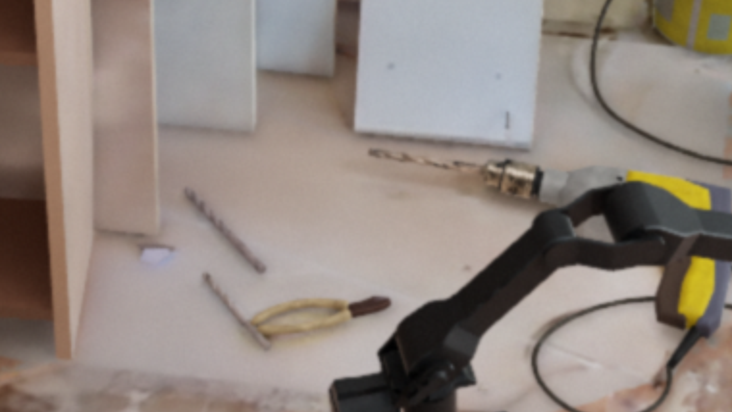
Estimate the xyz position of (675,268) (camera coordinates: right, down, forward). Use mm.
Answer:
(355, 72, 3552)

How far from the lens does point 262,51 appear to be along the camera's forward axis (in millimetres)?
3814

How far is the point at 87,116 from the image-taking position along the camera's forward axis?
349.1cm

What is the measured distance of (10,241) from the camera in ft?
11.522

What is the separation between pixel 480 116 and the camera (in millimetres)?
3723

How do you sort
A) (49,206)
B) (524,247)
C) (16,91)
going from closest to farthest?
1. (524,247)
2. (49,206)
3. (16,91)

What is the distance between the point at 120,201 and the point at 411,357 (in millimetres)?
601

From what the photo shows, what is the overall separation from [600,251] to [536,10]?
66.0cm

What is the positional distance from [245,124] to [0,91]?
1.111 ft

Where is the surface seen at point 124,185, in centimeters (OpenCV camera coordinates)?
(-28.1, -2.4, 359.4)

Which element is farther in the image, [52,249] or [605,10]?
[605,10]

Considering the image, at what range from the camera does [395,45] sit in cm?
369.5

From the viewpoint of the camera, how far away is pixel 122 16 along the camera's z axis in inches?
137.06

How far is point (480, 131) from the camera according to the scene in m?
3.731

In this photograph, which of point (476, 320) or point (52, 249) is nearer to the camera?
point (476, 320)

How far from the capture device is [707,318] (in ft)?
11.468

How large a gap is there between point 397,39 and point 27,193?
47.7cm
